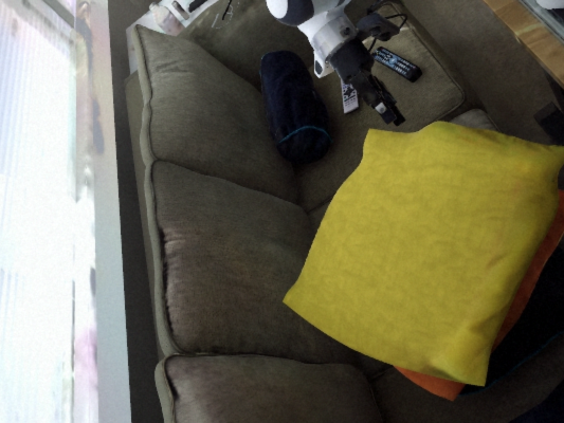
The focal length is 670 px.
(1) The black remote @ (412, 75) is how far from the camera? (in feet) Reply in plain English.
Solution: 6.3 feet from the camera.
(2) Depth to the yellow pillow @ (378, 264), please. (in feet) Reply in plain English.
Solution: I'd say 4.0 feet.
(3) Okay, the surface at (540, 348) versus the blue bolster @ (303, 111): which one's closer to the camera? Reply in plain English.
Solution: The surface at (540, 348) is nearer.
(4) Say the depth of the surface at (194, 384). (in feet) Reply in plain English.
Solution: Depth: 4.0 feet.
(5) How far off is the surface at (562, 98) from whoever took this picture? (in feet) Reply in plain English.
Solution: Roughly 5.0 feet from the viewpoint.
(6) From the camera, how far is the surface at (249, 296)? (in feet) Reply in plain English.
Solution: Its depth is about 4.7 feet.
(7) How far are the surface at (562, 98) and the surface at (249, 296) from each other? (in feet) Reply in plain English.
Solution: Straight line: 2.8 feet.
